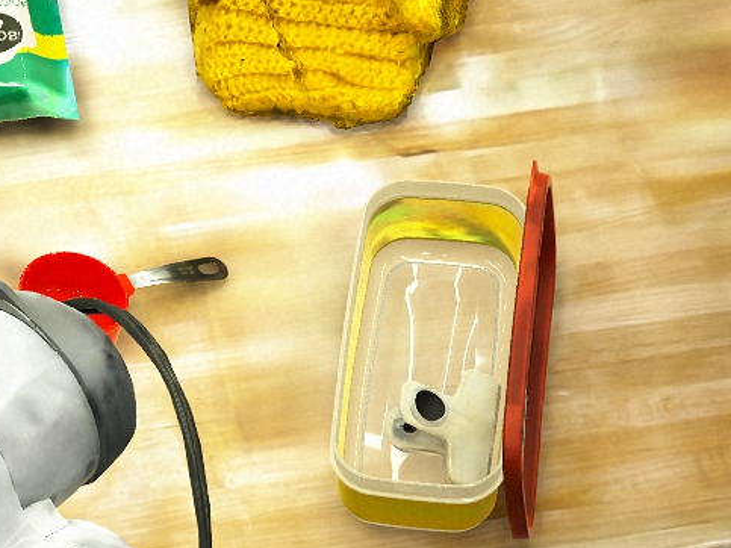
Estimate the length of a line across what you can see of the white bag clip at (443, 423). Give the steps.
True size ≈ 7.1 cm
Opposite edges: (385, 416), (496, 431)
Size in the image = sqrt((496 - 385)^2 + (431 - 416)^2) = 112 px
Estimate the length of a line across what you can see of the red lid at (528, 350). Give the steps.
True size ≈ 23.8 cm
Opposite edges: (512, 537), (545, 174)
Size in the image = sqrt((545 - 512)^2 + (537 - 174)^2) = 364 px
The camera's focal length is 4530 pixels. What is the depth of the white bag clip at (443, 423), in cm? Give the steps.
Depth = focal length * true size / size in the image = 4530 * 7.1 / 112 = 287.2 cm
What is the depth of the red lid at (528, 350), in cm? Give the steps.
Depth = focal length * true size / size in the image = 4530 * 23.8 / 364 = 296.2 cm
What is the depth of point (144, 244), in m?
3.017
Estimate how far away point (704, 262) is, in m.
2.995
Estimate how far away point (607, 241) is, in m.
3.007
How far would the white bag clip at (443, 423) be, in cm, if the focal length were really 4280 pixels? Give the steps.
Depth = focal length * true size / size in the image = 4280 * 7.1 / 112 = 271.3 cm
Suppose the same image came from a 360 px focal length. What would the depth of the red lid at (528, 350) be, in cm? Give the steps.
Depth = focal length * true size / size in the image = 360 * 23.8 / 364 = 23.5 cm
